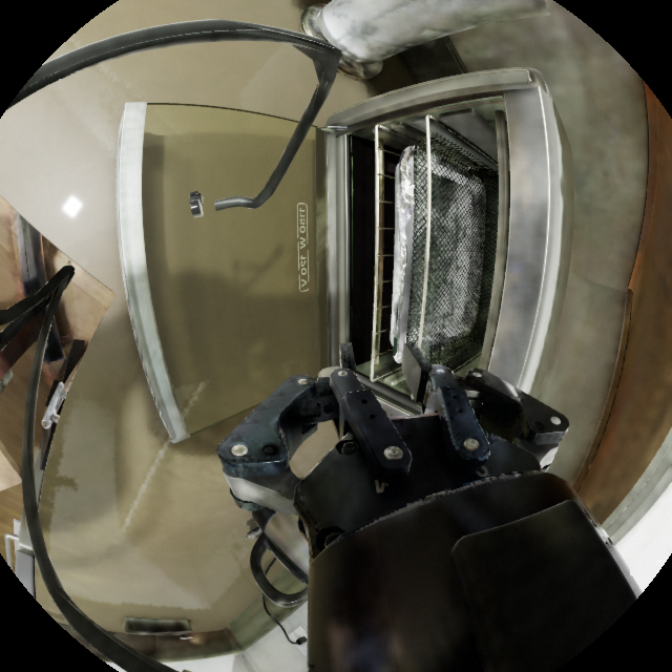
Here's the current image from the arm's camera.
What's the distance from my viewpoint to the frying basket @ (x=427, y=251)?
~0.248 m
For pixel (x=496, y=379) and pixel (x=428, y=61), which is farther from the camera?
pixel (x=428, y=61)
Estimate the real-world distance between pixel (x=496, y=379) and the frying basket @ (x=427, y=251).
~0.169 m
Pixel (x=578, y=173) is how far from the camera?
~0.323 m
Work out how far pixel (x=258, y=56) is from the camera's viewpoint.
~0.210 m
Pixel (x=380, y=413) and pixel (x=170, y=491): how much farther off is the second one?
~0.223 m
How much distance lies between pixel (x=428, y=61) and pixel (x=332, y=479), point to point?
~0.627 m
